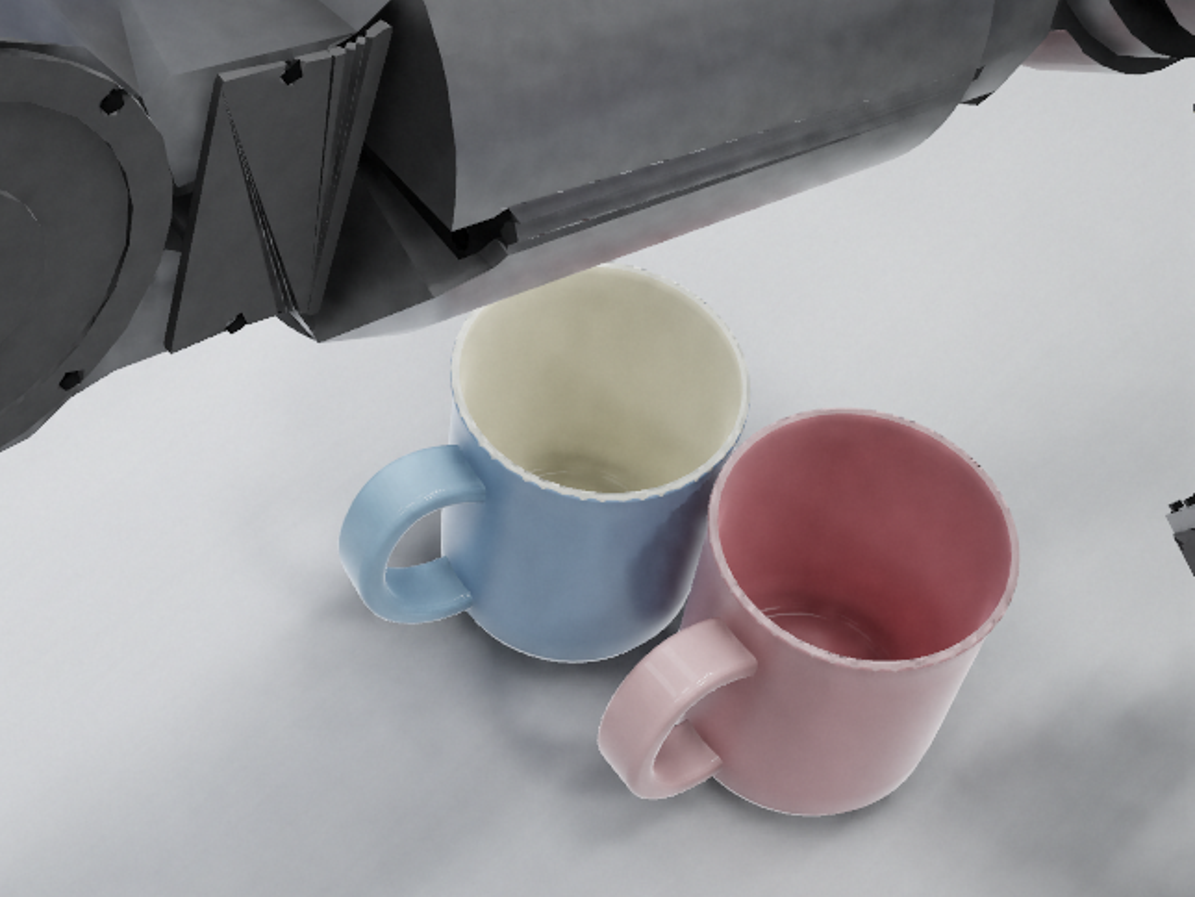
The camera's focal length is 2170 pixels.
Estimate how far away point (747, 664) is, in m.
0.553
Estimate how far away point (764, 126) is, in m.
0.311
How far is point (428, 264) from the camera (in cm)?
28.9
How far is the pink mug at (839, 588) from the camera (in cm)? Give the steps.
True size ≈ 11.4 cm
Endpoints: (740, 796), (919, 424)
Size in pixels = √((919 - 740)² + (796 - 424)²) = 413 px
Distance = focal length · true size / size in pixels = 2170 · 11.4 / 413 = 59.9 cm
